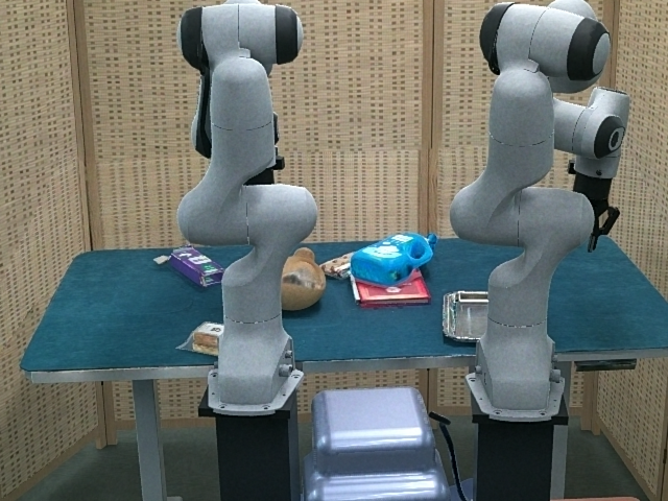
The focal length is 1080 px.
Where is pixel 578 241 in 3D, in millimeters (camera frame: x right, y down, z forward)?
(431, -16, 1908)

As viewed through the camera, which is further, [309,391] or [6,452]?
[309,391]

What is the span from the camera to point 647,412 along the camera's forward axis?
292.0 centimetres

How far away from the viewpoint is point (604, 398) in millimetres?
3256

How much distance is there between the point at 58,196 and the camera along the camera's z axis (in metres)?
2.997

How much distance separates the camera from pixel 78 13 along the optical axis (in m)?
2.943

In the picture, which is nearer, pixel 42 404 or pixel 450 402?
pixel 42 404

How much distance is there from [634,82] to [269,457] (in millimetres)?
1471

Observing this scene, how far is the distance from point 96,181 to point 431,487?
1.630 meters

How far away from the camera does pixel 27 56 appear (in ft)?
9.204

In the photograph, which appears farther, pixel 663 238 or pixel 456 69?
pixel 456 69

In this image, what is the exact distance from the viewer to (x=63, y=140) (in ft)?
9.779

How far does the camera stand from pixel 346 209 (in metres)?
3.153

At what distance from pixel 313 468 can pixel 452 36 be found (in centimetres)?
152.0

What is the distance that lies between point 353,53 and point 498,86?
4.200ft

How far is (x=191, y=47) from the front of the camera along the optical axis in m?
1.866

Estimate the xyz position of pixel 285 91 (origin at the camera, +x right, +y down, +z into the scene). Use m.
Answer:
(-0.135, -0.444, 3.020)

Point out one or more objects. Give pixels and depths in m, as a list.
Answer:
- blue detergent bottle (384, 260): 2.502 m
- purple carton (187, 255): 2.711 m
- red rectangular block (420, 294): 2.470 m
